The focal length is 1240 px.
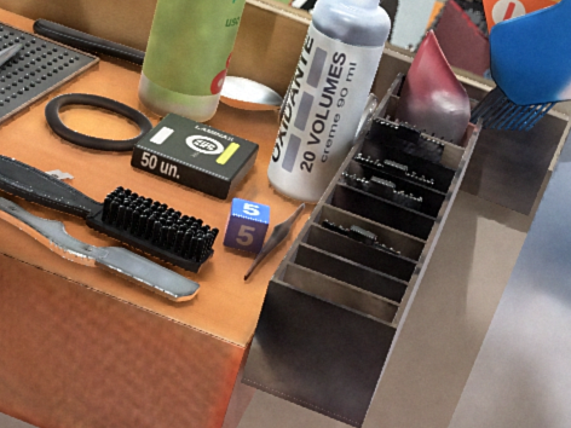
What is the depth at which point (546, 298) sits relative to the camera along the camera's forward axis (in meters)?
0.888

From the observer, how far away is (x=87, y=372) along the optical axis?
630 millimetres

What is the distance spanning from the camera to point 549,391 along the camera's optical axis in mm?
917

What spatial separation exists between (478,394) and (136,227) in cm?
38.8

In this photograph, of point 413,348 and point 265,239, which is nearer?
point 265,239

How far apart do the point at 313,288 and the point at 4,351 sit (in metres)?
0.166

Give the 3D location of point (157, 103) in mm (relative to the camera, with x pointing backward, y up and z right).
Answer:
(-794, 71, -81)

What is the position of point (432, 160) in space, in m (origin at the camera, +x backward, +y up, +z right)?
(-0.726, 0.032, 0.087)

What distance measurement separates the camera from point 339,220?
654 millimetres

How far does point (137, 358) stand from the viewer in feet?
2.028

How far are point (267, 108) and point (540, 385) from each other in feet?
0.970

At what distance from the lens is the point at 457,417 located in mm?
948

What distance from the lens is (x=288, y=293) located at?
0.582 meters

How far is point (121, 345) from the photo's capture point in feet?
2.026

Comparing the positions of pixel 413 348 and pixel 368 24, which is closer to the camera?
pixel 368 24

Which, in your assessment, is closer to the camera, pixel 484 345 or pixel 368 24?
pixel 368 24

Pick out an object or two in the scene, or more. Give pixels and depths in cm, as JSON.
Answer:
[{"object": "green bottle", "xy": [197, 80], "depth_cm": 78.5}, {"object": "blue plastic comb", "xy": [530, 69], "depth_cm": 77.6}, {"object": "white plastic bottle", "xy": [336, 102], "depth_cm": 71.4}, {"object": "small black brush", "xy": [30, 184], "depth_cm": 66.3}]

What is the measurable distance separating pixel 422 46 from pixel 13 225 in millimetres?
289
